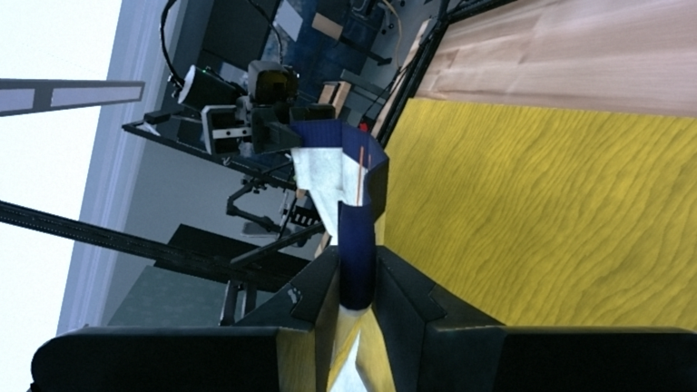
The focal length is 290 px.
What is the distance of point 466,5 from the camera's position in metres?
0.547

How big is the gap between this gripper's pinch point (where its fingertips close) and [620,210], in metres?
0.124

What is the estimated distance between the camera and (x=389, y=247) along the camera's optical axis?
31.6 centimetres

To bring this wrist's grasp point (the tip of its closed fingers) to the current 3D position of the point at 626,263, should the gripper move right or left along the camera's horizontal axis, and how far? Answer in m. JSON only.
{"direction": "right", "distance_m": 0.115}

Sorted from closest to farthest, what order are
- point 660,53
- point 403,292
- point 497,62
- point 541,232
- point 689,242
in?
point 403,292, point 689,242, point 541,232, point 660,53, point 497,62

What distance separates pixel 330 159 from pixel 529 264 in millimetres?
232

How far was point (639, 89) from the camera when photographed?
243mm

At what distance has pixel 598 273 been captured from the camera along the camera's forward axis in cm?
13.2

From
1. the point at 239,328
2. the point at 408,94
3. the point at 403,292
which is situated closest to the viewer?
the point at 239,328

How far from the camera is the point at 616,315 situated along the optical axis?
12.1 cm

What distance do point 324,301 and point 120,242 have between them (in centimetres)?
80.3

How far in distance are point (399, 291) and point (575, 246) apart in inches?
4.86

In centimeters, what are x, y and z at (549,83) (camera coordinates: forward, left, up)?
(33.1, -22.7, 12.7)

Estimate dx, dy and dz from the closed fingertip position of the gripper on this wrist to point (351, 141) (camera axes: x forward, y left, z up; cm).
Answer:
(18.2, 0.0, 7.9)

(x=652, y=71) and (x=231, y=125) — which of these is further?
(x=231, y=125)

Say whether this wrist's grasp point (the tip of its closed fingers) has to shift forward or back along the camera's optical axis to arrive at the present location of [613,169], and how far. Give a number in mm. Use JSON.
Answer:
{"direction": "forward", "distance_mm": 32}

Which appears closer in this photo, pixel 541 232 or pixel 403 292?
pixel 403 292

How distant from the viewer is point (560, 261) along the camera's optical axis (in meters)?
0.149

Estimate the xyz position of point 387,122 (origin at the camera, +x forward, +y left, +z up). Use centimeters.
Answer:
(73.6, -9.7, 18.4)

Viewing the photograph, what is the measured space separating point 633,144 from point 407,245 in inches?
7.11

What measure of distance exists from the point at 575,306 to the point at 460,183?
124 millimetres

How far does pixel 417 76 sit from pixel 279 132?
42.2 centimetres

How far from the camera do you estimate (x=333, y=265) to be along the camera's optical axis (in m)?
0.086

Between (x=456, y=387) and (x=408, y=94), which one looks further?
(x=408, y=94)

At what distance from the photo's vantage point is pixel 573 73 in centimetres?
30.6

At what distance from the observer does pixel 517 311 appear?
0.161 metres

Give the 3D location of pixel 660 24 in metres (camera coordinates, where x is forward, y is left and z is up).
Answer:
(0.245, -0.261, 0.144)
